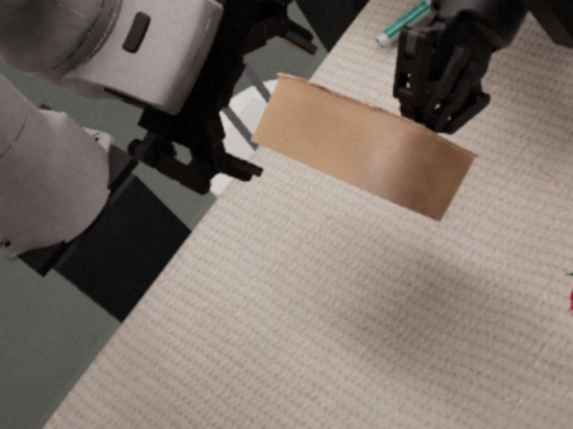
Can you see whether the surface at 108,174 or the light brown box at 359,136 is farther from the camera?
the surface at 108,174
Can you see whether the surface at 124,44 or the surface at 463,95 is farther from the camera?
the surface at 463,95
Can you see whether the surface at 120,227 or the surface at 315,162 is farther from the camera?
the surface at 120,227
What's the camera's distance to the surface at 121,278 (m)?
1.253 meters
Distance of the surface at 97,242 from the lens (m)?
1.205 meters
